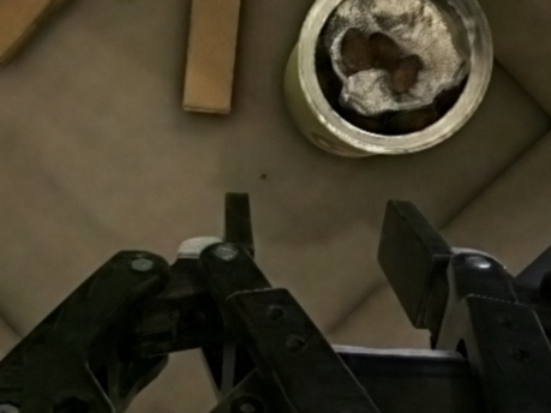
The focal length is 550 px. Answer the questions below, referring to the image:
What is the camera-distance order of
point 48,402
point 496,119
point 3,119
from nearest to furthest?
point 48,402, point 3,119, point 496,119

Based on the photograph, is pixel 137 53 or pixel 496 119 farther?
pixel 496 119

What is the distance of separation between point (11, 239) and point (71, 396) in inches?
9.76

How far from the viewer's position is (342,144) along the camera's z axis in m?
0.272

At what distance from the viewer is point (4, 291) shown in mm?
294

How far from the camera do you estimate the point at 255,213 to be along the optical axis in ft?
1.016

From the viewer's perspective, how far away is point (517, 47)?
30.1 cm

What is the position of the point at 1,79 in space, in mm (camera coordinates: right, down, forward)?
(-154, -71, 292)

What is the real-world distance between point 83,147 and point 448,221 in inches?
8.20

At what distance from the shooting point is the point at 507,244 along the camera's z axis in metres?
0.256

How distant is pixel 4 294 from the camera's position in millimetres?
294

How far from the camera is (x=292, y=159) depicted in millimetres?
311

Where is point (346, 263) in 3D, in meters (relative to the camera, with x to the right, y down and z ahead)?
(0.038, 0.032, 0.316)

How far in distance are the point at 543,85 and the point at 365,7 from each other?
112 mm

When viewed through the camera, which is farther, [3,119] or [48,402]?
[3,119]

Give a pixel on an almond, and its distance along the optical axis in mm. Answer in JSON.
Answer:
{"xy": [355, 58], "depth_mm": 261}

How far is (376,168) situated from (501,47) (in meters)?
0.090

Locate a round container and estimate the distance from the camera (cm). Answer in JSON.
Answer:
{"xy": [443, 45], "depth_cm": 27.2}

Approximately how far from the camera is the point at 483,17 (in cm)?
25.6
